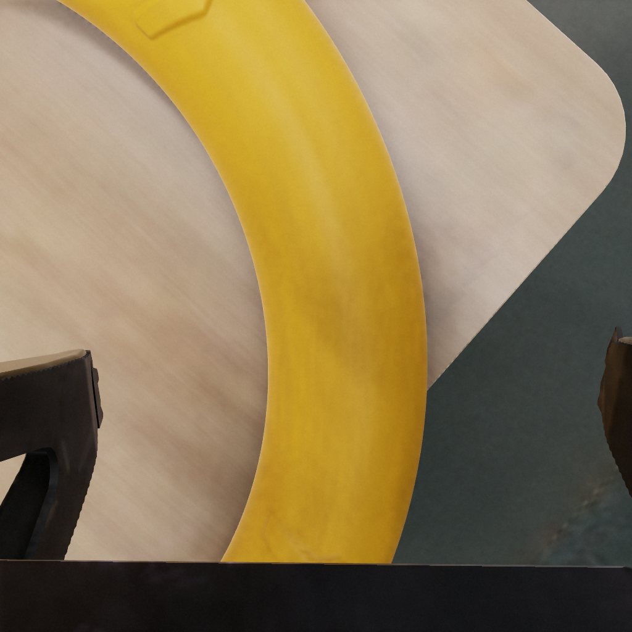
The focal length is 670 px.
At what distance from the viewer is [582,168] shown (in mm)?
184

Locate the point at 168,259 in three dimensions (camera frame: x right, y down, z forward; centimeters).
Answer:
(-4.1, -1.6, 18.6)

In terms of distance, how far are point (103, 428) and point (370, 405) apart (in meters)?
0.086

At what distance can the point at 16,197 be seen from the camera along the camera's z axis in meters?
0.185

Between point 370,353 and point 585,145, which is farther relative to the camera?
point 585,145

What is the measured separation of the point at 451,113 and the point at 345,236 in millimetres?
63

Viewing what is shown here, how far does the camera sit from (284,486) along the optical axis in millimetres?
153

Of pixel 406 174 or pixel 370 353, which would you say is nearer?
pixel 370 353

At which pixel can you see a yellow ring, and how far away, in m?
(321, 463), 0.148 m

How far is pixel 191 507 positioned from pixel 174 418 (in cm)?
2.6

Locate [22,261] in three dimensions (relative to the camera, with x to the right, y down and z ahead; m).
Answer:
(-0.082, -0.015, 0.187)

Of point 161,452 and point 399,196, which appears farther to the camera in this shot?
point 161,452

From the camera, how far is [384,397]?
0.484ft

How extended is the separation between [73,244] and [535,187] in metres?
0.129

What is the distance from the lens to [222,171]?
155 mm

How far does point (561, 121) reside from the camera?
182mm

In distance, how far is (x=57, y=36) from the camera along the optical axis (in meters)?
0.181

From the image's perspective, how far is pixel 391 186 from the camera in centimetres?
15.2
